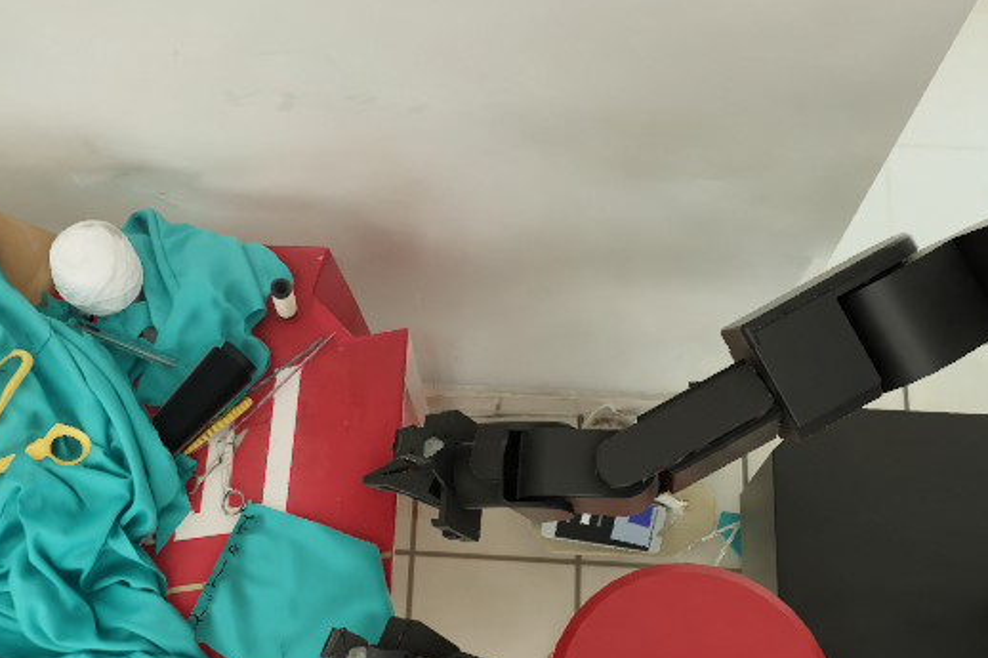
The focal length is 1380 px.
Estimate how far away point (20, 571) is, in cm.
117.1
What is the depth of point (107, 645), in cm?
118.6
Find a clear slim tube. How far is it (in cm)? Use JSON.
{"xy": [90, 329], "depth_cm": 129.1}
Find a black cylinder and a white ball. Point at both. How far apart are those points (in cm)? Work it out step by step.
Black cylinder: at (218, 374), depth ≈ 124.3 cm
White ball: at (107, 267), depth ≈ 123.9 cm
Difference in the image plane ≈ 13.7 cm
Depth difference = 124.3 − 123.9 = 0.4 cm
Straight-line distance = √(difference in the image plane² + depth difference²) = √(13.7² + 0.4²) = 13.7 cm
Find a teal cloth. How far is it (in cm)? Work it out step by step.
Position in the image: (178, 508)
Edge pixels: (169, 537), (188, 456)
Size in the image = √((188 − 169)² + (537 − 456)²) = 83 px
Real size ≈ 7.6 cm
Distance from the camera = focal length × real size / size in the image = 1380 × 7.6 / 83 = 126.4 cm
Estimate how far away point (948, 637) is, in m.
1.642
